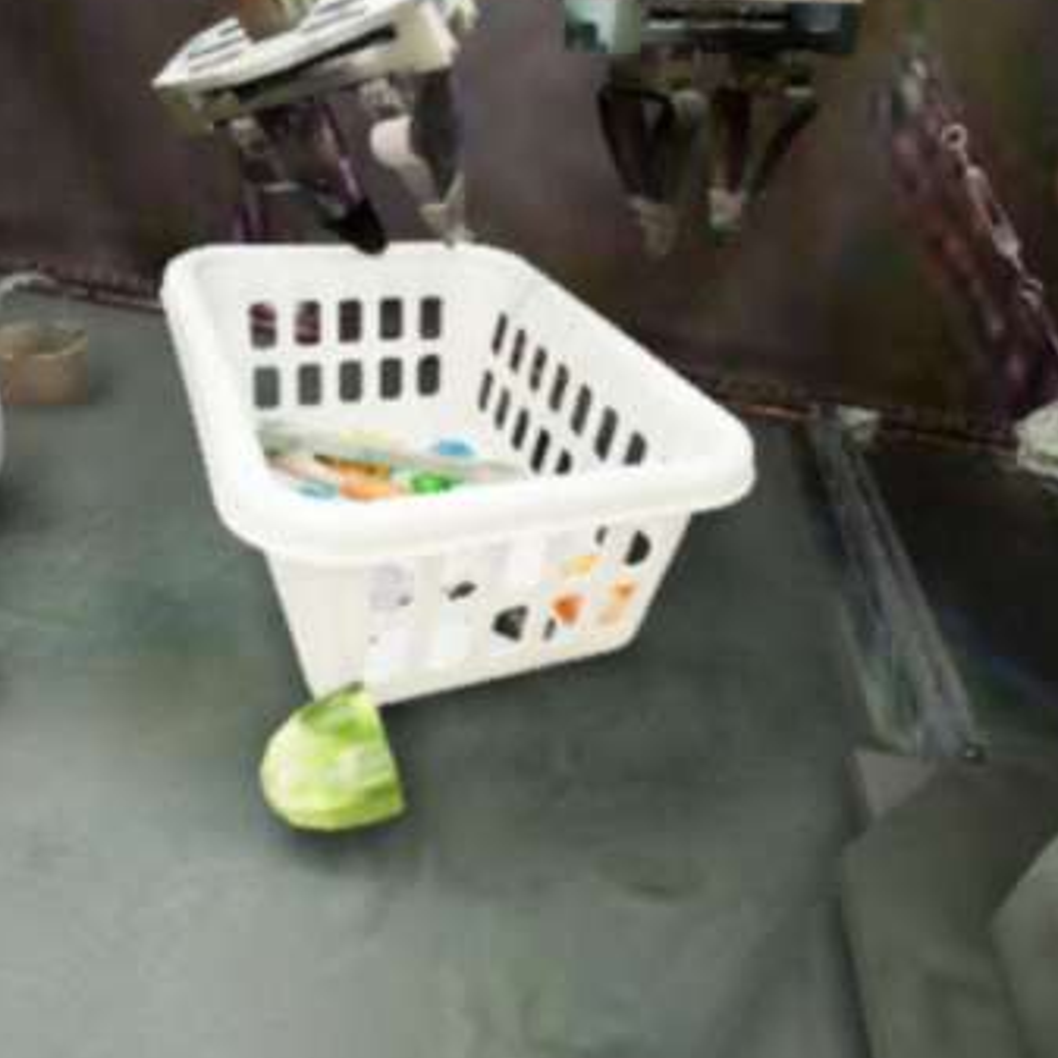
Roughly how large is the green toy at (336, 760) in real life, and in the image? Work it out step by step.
Real size ≈ 4.2 cm
Endpoints: (264, 783), (388, 744)
Size in the image = √((388 - 264)² + (783 - 744)²) = 130 px
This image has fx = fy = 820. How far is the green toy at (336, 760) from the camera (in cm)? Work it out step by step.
Depth = focal length × real size / size in the image = 820 × 4.2 / 130 = 26.5 cm
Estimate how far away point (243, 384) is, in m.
0.469
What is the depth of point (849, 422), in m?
0.567
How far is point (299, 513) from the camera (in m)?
0.241
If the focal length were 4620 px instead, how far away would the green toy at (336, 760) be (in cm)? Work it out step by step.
Depth = focal length × real size / size in the image = 4620 × 4.2 / 130 = 149.3 cm
